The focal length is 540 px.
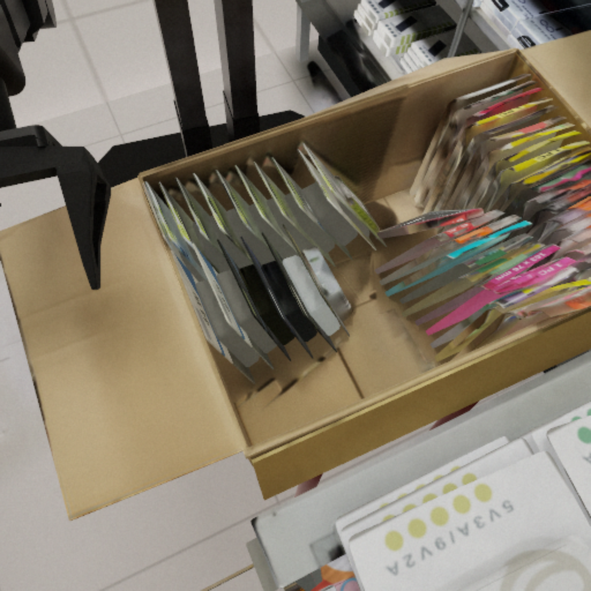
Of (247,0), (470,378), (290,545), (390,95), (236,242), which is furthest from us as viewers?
(247,0)

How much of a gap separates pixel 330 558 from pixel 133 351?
27.9 cm

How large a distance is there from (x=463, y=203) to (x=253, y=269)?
0.970ft

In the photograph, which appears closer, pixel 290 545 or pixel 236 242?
pixel 290 545

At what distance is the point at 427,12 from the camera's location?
153.8 cm

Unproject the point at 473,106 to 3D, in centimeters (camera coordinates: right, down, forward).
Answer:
(20.5, -21.7, 62.0)

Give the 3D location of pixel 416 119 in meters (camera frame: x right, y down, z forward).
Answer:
(0.153, -0.223, 0.683)

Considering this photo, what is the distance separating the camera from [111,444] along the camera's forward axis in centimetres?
45.0

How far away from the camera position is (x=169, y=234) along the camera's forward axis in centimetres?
52.9

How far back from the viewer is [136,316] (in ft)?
1.64

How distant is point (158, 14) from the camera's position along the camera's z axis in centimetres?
76.8

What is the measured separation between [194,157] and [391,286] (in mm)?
315

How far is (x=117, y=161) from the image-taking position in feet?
4.52

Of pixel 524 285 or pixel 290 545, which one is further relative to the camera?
pixel 524 285

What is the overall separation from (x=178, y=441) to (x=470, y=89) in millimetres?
548

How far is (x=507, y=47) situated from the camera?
1.07 meters

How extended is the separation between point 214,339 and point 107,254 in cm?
13.4

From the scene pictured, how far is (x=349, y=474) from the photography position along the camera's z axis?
0.969 ft

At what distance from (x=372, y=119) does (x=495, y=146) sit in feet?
0.49

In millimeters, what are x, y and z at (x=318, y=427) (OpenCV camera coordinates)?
(19, 111, 453)

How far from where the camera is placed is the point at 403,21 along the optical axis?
4.977 ft

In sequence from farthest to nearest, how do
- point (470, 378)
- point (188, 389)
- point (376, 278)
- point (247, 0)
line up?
point (247, 0) > point (376, 278) > point (470, 378) > point (188, 389)

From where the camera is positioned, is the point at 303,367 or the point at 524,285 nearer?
the point at 524,285
